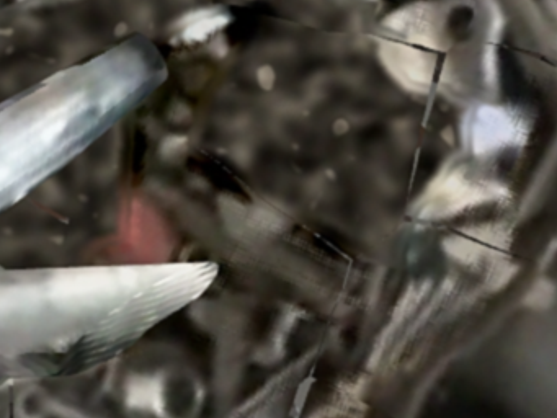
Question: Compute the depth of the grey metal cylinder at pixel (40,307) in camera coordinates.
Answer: 0.55 m

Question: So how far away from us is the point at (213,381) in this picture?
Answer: 0.57 m

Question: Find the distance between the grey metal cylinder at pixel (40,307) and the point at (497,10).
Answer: 0.11 m

